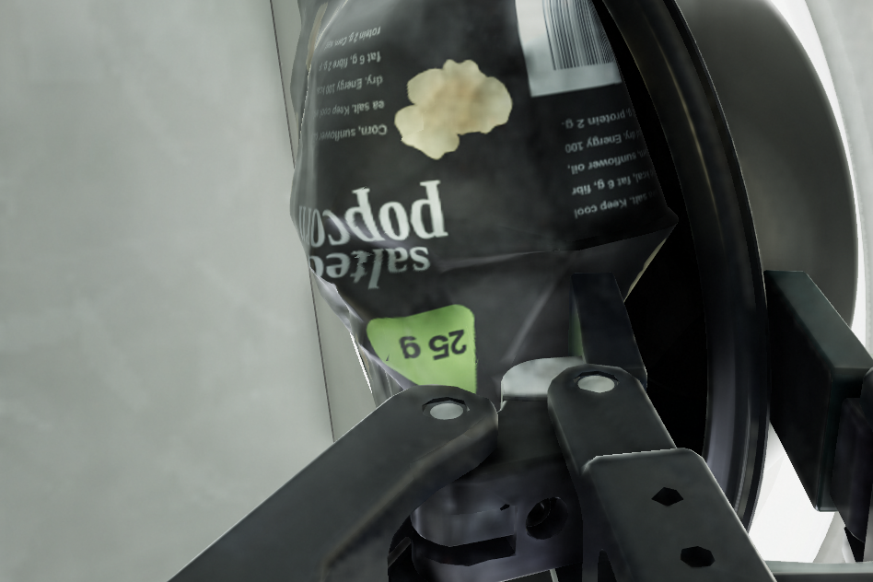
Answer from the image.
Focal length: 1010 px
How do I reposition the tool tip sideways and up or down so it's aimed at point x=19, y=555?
Left: 229 mm, then down: 197 mm
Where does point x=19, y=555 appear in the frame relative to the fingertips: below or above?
Below
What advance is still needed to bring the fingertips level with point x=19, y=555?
200 mm
